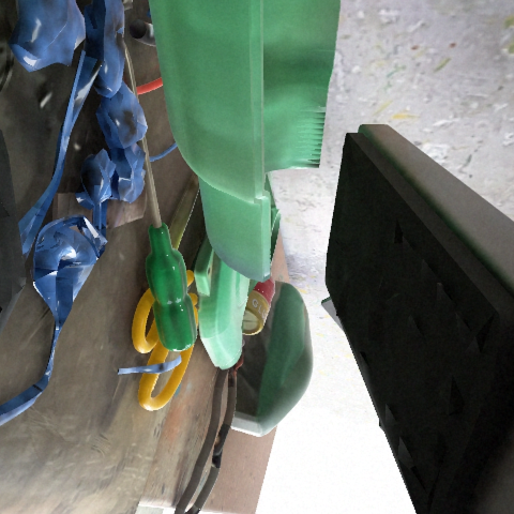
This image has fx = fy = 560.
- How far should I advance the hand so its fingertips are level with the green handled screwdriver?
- about 17.2 centimeters
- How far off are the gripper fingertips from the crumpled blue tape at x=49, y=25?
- about 11.6 centimeters
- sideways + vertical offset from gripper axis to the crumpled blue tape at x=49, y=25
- left 4.0 centimeters, up 1.2 centimeters
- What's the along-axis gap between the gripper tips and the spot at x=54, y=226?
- about 11.1 centimeters
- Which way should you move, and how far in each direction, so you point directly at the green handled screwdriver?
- left 1.1 centimeters, down 12.6 centimeters
